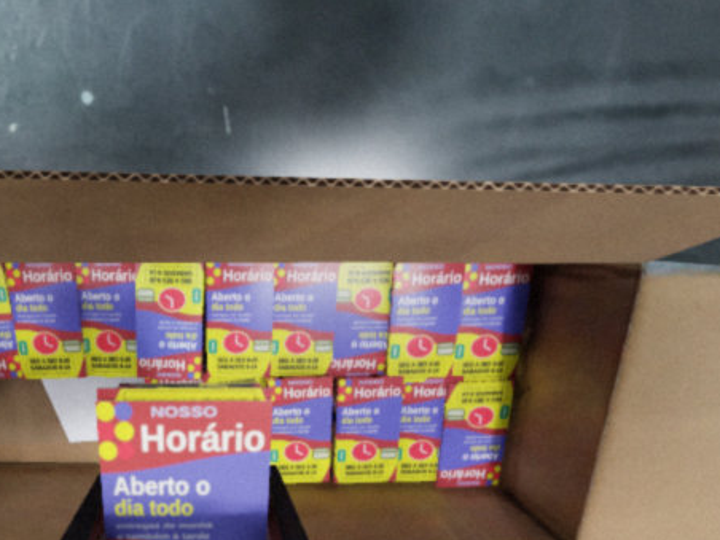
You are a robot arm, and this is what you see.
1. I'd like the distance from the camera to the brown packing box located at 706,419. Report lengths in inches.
It's 13.6 inches away.
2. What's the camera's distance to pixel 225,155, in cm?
The camera is 40.6 centimetres from pixel 225,155.
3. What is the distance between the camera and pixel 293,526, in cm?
Roughly 14.0 centimetres.
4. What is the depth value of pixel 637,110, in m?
0.491 metres or so.
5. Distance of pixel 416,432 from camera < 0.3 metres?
No.
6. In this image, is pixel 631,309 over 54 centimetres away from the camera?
No.
